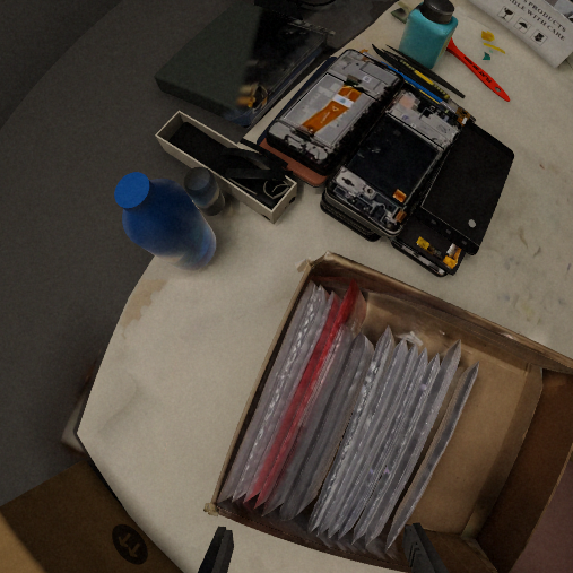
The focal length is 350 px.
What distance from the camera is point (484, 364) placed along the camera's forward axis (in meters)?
0.310

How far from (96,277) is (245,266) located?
0.162 metres

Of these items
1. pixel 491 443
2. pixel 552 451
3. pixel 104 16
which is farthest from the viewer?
pixel 104 16

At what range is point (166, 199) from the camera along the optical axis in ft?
0.711

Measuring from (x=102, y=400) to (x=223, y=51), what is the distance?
15.75 inches

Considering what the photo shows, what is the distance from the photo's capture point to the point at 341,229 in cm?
33.5

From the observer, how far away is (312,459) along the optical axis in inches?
9.15

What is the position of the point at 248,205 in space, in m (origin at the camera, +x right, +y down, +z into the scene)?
(-0.037, -0.079, 0.333)

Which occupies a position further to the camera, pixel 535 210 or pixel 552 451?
pixel 535 210

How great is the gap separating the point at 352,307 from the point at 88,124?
0.387 metres

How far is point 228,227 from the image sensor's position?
337mm

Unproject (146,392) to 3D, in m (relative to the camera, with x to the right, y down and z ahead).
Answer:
(-0.138, 0.101, 0.315)

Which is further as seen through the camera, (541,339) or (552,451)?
(541,339)

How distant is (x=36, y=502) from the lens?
0.668ft

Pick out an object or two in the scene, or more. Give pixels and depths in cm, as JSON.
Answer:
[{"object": "dark flat case", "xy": [249, 62], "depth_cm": 33.5}, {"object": "phone assembly", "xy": [392, 148], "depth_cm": 30.5}, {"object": "black phone screen", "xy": [445, 211], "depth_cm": 30.9}, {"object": "turquoise bottle", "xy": [424, 25], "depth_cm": 30.1}, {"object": "blue bottle", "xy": [188, 244], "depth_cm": 25.9}]

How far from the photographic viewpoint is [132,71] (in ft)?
1.233

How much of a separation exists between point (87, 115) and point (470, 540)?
0.677 m

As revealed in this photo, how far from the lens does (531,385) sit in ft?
0.999
